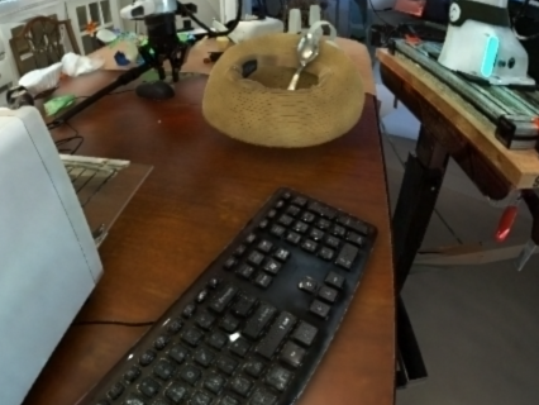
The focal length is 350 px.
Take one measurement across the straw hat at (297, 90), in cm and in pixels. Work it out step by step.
Real size ≈ 26.6 cm
Edge pixels: (204, 90), (364, 90)
Size in the image = 364 - 204 = 160 px
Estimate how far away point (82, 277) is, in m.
0.29
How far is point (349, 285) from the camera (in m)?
0.32
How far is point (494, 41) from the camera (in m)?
0.47
